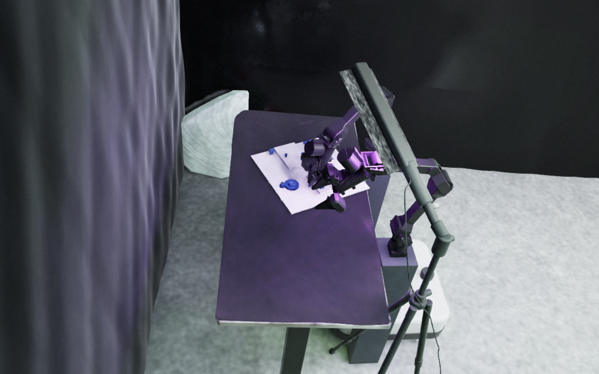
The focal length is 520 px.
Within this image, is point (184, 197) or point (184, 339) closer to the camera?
point (184, 339)

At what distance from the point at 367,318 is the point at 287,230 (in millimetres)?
471

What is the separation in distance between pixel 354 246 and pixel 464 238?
4.545 feet

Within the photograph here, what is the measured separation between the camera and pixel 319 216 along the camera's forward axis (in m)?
2.08

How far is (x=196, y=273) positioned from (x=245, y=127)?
84.3 cm

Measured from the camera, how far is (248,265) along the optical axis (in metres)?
1.86

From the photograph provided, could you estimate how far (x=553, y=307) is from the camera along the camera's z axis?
279.9 cm

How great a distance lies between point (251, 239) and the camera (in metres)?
1.95

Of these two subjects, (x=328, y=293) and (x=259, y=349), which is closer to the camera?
(x=328, y=293)

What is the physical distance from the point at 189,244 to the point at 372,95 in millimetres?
1664

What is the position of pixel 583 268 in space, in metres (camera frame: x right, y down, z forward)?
(1.694, 0.488, 3.030)

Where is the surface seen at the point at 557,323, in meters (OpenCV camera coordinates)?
(1.382, 0.734, 2.725)

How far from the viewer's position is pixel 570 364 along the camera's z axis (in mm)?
2553

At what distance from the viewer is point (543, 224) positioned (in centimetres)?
327.0

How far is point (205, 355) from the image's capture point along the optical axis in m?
2.41

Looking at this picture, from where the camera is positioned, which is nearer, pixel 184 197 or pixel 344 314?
pixel 344 314

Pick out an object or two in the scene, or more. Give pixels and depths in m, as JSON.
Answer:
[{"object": "light stand", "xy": [367, 87], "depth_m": 1.571}]

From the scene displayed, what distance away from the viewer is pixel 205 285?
268.8 cm
